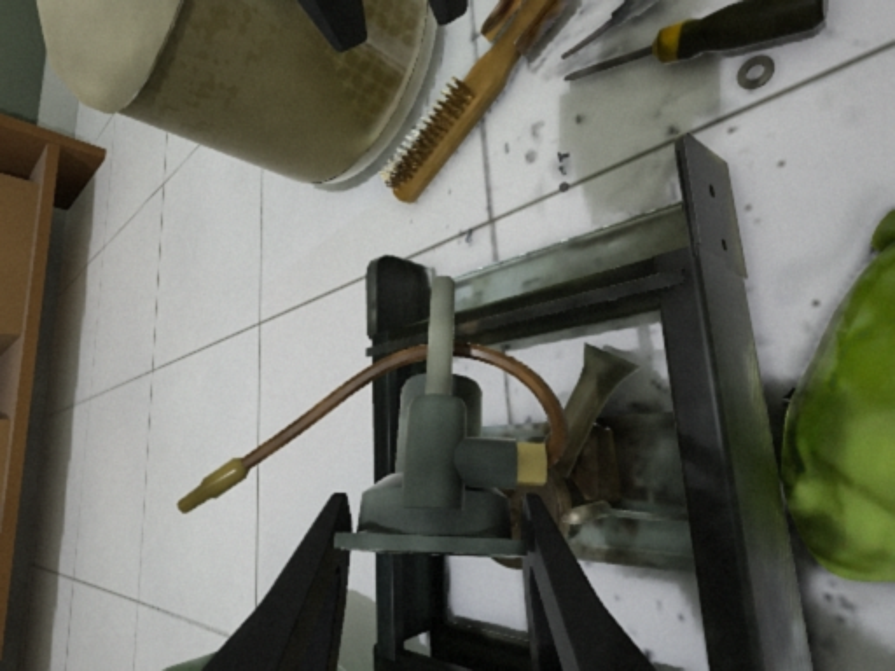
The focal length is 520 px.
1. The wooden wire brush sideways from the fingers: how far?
right by 1.5 centimetres
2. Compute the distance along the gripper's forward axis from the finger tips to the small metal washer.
28.2 centimetres
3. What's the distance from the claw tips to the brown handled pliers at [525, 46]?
41.1 centimetres
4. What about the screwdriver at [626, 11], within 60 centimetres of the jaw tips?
yes
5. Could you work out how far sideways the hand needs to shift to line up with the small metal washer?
right by 18.6 centimetres
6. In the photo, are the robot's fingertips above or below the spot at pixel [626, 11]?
below
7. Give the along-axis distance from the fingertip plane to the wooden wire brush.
42.9 centimetres
